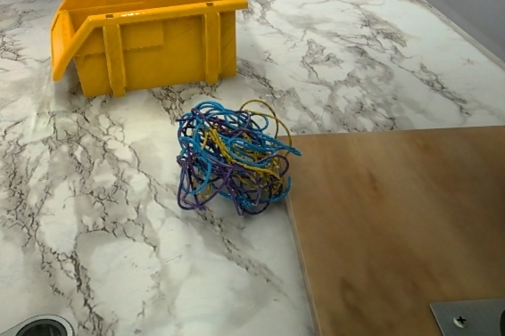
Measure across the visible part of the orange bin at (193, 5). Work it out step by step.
Actual size ≈ 17.8 cm
Edges: (50, 40), (235, 23)
Size in the image = √((235 - 50)² + (40 - 23)²) = 186 px
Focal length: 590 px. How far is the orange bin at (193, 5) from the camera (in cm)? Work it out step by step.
Distance from the camera = focal length × actual size / size in the image = 590 × 17.8 / 186 = 56.5 cm
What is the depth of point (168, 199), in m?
0.415
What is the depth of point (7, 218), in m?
0.401
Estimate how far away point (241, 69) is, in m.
0.587
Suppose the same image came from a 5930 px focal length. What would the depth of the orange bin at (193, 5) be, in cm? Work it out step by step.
Distance from the camera = focal length × actual size / size in the image = 5930 × 17.8 / 186 = 567.5 cm
